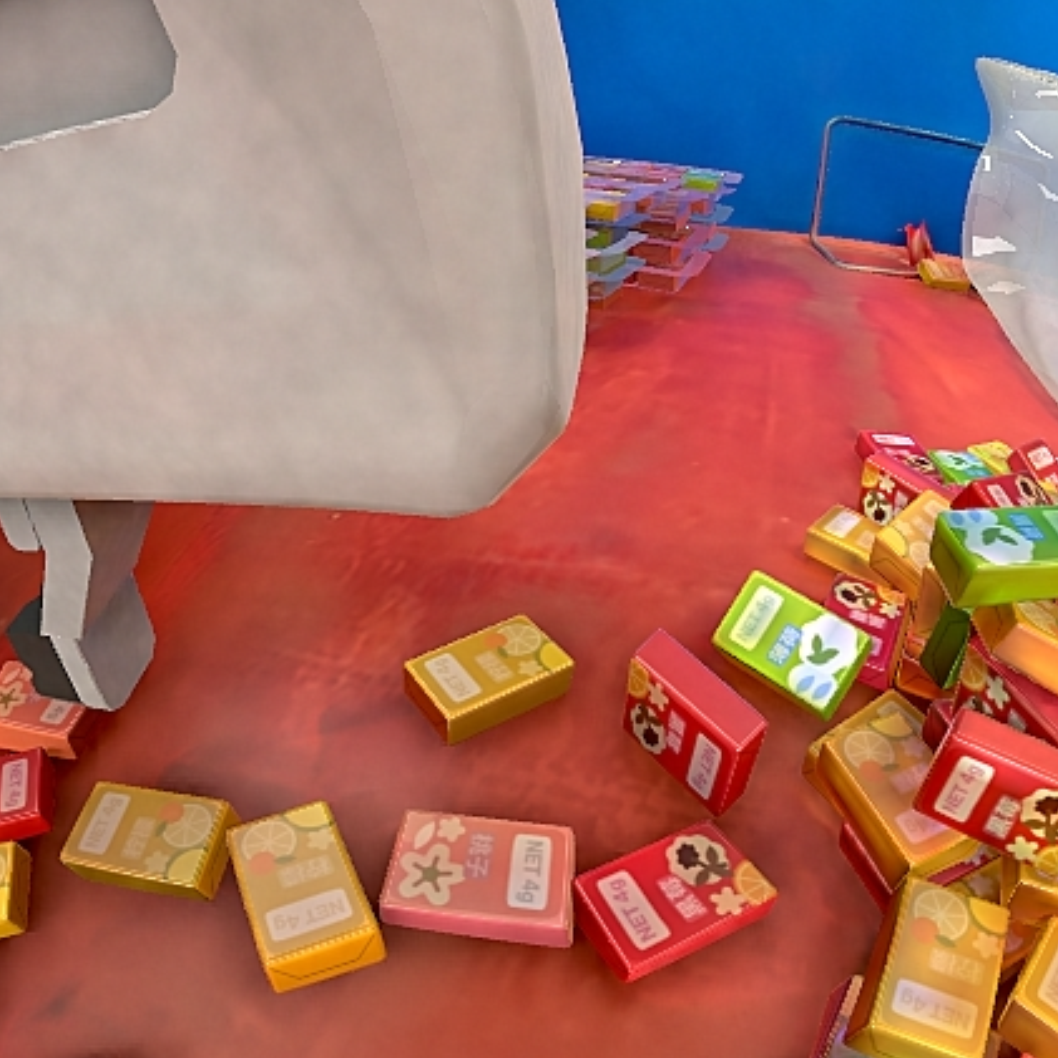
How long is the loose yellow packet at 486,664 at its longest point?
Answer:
It comes to about 2.7 cm.
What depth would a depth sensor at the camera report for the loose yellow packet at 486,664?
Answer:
That's 14.2 cm.
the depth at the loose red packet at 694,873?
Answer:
Close to 10.8 cm.
